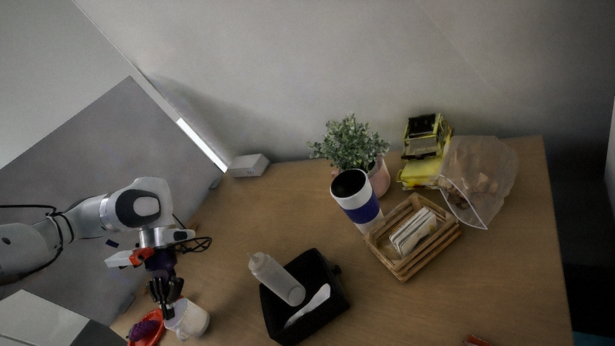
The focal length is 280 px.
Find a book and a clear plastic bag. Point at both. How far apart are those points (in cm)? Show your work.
Book: at (421, 232), depth: about 52.0 cm
Clear plastic bag: at (477, 190), depth: about 53.0 cm
Gap in the image plane: about 13.5 cm
Depth gap = 53.0 - 52.0 = 1.0 cm
Distance = sqrt(gap in the image plane^2 + depth gap^2) = sqrt(13.5^2 + 1.0^2) = 13.5 cm
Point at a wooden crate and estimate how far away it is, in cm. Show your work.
Pixel: (384, 245)
Opposite edges: (381, 260), (441, 208)
Size in pixels = sqrt((441 - 381)^2 + (260 - 208)^2) = 79 px
True size: about 16.3 cm
Depth = focal length * true size / size in pixels = 280 * 16.3 / 79 = 57.8 cm
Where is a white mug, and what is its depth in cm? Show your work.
Pixel: (196, 324)
Opposite edges: (174, 313), (202, 332)
Size in pixels = sqrt((202 - 174)^2 + (332 - 313)^2) = 34 px
True size: about 8.9 cm
Depth = focal length * true size / size in pixels = 280 * 8.9 / 34 = 73.3 cm
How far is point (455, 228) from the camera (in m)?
0.556
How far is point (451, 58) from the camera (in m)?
0.628
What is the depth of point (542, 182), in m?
0.565
